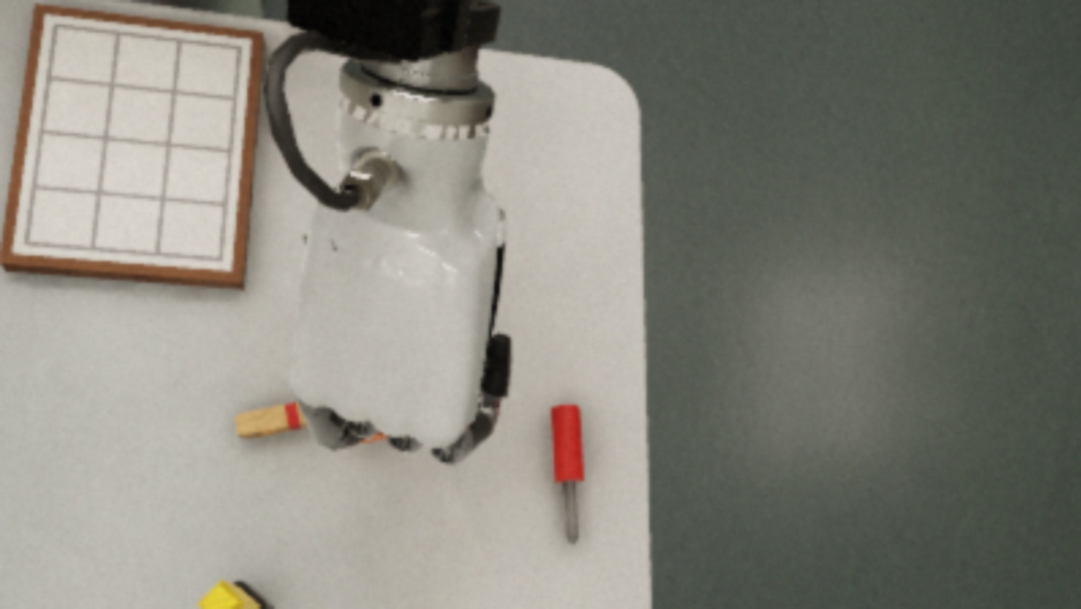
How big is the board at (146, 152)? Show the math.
Actual size ≈ 12.2 cm
Endpoints: (16, 136), (254, 166)
Apparent size = √((254 − 16)² + (166 − 136)²) = 240 px
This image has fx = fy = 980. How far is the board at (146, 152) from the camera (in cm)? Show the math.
Depth = focal length × actual size / apparent size = 980 × 12.2 / 240 = 49.8 cm
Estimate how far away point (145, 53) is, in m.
0.541
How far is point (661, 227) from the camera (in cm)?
135.4
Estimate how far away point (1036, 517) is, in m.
1.375
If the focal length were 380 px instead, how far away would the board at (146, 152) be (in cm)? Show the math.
Depth = focal length × actual size / apparent size = 380 × 12.2 / 240 = 19.3 cm
